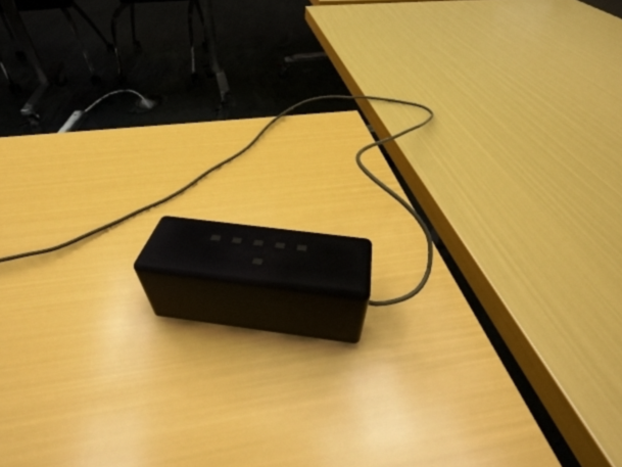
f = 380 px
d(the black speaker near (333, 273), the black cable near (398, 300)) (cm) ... 6
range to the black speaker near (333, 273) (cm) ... 30
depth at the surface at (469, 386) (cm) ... 32
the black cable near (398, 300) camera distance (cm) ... 31
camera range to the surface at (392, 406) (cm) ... 30
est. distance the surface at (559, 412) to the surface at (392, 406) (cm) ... 13
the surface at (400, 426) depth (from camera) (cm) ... 29
